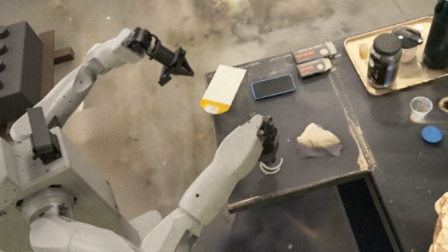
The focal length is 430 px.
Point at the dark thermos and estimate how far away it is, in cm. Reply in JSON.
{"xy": [440, 36], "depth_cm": 142.4}
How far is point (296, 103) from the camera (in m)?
1.572
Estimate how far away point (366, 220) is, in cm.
187.5
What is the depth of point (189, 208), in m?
1.131
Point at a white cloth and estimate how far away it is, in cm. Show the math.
Position in the image: (317, 141)
Endpoints: (297, 141), (339, 138)
Span in the image = √((339 − 297)² + (141 − 138)²) = 42 px
Physical span ≈ 14.0 cm
Distance from the camera = focal length × physical span / span in the image = 430 × 14.0 / 42 = 143.3 cm
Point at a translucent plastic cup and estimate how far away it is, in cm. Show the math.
Position in the image: (419, 107)
Endpoints: (421, 97), (421, 121)
Span in the image = 121 − 97 = 24 px
Physical span ≈ 7.9 cm
Distance from the camera = focal length × physical span / span in the image = 430 × 7.9 / 24 = 141.5 cm
